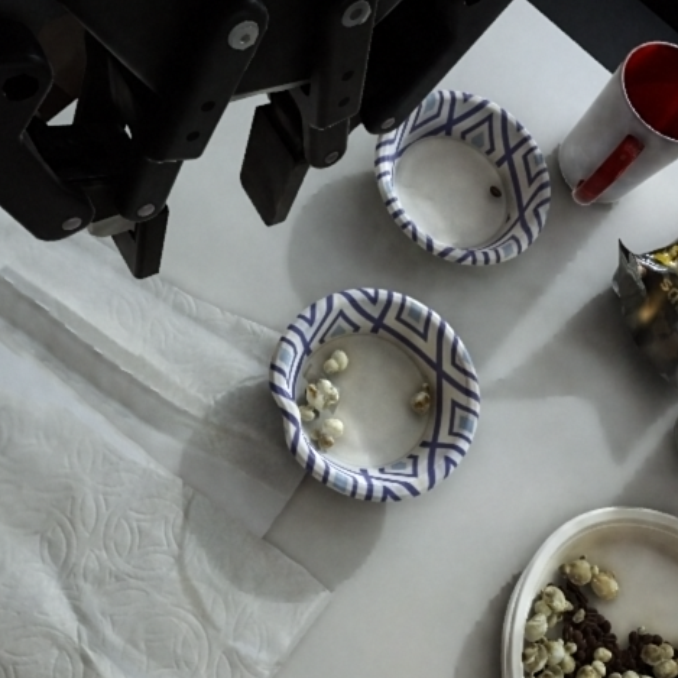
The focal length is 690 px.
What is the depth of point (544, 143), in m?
0.618
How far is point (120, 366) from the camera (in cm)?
46.3
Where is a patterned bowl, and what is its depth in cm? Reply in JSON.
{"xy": [373, 399], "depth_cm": 51.3}
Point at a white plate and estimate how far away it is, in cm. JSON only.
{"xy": [649, 551], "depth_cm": 54.1}
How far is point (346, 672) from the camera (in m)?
0.462
